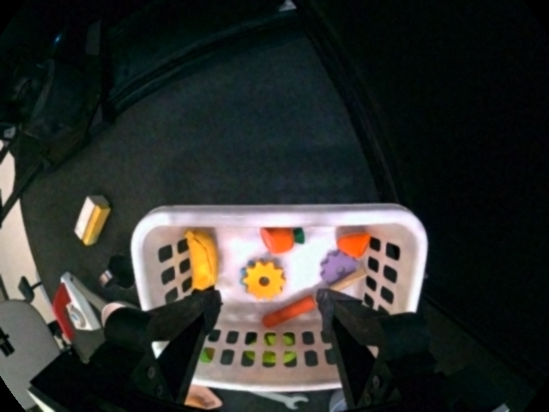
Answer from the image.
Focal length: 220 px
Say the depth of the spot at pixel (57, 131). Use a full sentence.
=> The depth of the spot at pixel (57, 131) is 8.5 inches.
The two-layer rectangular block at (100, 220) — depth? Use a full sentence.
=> The depth of the two-layer rectangular block at (100, 220) is 10.5 inches.
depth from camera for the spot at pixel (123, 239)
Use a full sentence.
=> The spot at pixel (123, 239) has a depth from the camera of 11.4 inches.
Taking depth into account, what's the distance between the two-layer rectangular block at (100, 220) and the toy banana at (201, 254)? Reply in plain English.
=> Straight-line distance, the two-layer rectangular block at (100, 220) to the toy banana at (201, 254): 7.2 inches.
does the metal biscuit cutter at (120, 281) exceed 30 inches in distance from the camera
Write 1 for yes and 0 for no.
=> 0
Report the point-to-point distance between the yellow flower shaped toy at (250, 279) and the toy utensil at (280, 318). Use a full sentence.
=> A straight line from the yellow flower shaped toy at (250, 279) to the toy utensil at (280, 318) would be 2.7 inches long.
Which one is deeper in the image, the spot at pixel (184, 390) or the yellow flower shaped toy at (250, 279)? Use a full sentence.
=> In this photo, of the yellow flower shaped toy at (250, 279) and the spot at pixel (184, 390), the more distant one is the yellow flower shaped toy at (250, 279).
